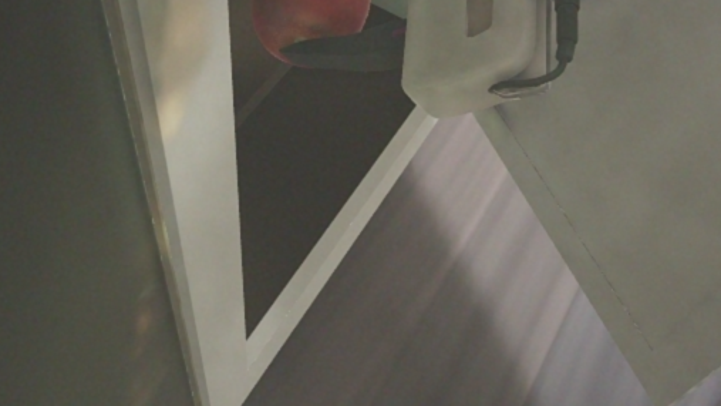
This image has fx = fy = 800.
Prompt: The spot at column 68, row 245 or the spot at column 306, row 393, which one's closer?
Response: spot at column 68, row 245

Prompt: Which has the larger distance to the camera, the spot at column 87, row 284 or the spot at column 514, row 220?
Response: spot at column 514, row 220

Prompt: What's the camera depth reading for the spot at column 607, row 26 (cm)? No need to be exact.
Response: 70

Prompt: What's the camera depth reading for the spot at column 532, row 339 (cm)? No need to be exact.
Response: 98

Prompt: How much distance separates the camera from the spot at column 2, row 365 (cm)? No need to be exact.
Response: 34

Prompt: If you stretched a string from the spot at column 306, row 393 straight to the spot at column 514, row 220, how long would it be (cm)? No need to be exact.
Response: 36

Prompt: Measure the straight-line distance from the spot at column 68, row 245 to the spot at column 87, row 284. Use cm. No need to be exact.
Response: 4

